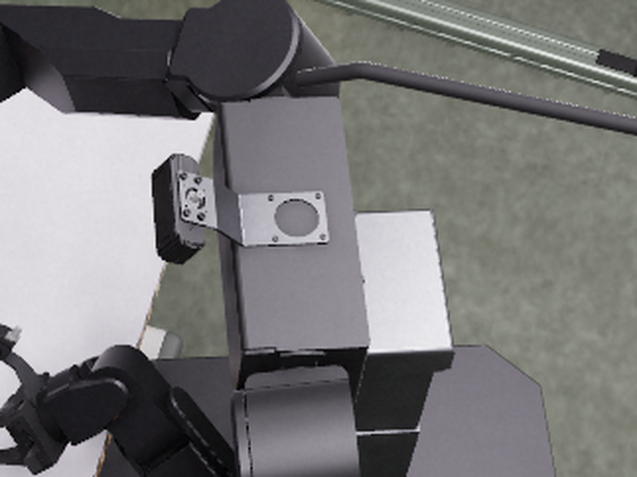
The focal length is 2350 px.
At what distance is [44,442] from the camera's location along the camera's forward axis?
7.518ft

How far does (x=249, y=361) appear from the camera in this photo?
203.2 centimetres

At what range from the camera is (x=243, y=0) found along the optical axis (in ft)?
7.255

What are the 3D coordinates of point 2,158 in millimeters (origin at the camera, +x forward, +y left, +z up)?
(2655, 356, 90)

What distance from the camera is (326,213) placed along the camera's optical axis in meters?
2.095

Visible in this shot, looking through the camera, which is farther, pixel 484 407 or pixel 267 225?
pixel 484 407

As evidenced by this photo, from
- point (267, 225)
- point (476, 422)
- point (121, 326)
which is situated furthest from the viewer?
point (476, 422)

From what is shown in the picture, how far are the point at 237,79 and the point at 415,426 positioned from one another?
1.322ft

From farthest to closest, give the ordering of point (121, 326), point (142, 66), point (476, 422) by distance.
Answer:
point (476, 422), point (121, 326), point (142, 66)

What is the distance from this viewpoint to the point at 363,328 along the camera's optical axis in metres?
2.039

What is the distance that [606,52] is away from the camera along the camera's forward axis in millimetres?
3489

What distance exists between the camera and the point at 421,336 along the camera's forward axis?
217.3 cm

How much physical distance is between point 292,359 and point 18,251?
2.136 ft

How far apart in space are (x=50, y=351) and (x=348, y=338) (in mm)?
595

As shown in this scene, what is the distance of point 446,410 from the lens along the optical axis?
2945mm

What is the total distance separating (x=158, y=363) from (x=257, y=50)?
0.842 meters

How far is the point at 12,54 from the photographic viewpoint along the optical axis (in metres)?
2.385

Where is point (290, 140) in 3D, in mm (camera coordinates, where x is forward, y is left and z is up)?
(2131, 25, 88)

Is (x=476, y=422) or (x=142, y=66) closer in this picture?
(x=142, y=66)

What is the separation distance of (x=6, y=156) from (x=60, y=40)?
383 millimetres

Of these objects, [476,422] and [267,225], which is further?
[476,422]

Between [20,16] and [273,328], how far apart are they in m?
0.514

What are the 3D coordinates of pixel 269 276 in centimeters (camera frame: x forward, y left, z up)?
(205.6, 4.3, -3.4)
